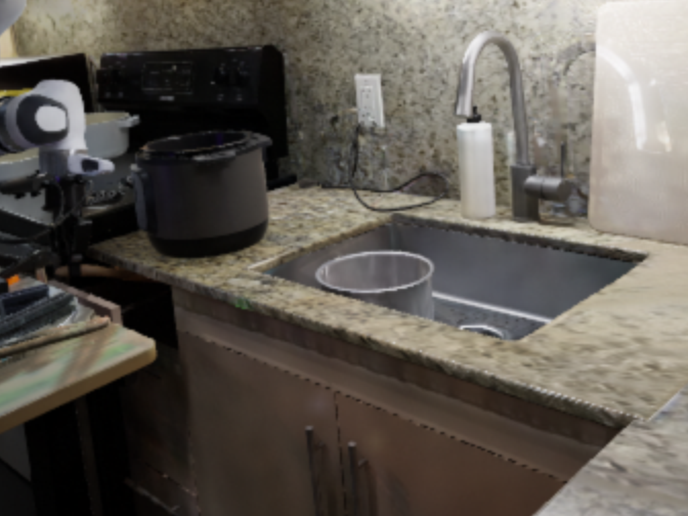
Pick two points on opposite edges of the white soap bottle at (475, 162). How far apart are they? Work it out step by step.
Real size ≈ 18.3 cm
Edge pixels: (473, 123), (479, 220)
Size in pixels = √((479 - 473)² + (220 - 123)²) = 97 px
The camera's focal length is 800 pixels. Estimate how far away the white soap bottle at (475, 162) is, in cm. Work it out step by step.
Distance from the camera = focal length × real size / size in pixels = 800 × 18.3 / 97 = 150.9 cm
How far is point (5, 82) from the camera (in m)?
2.384
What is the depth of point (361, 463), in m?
1.113
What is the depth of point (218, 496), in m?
1.446
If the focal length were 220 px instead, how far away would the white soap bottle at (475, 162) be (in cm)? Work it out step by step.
Distance from the camera = focal length × real size / size in pixels = 220 × 18.3 / 97 = 41.5 cm
